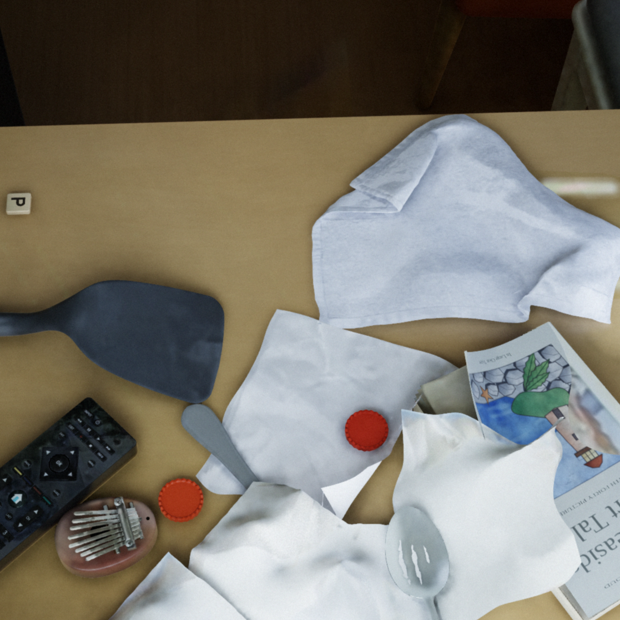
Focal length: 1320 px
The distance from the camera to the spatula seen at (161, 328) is 38.9 inches.
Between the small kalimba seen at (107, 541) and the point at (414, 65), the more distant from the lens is the point at (414, 65).
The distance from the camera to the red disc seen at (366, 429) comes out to 37.8 inches.
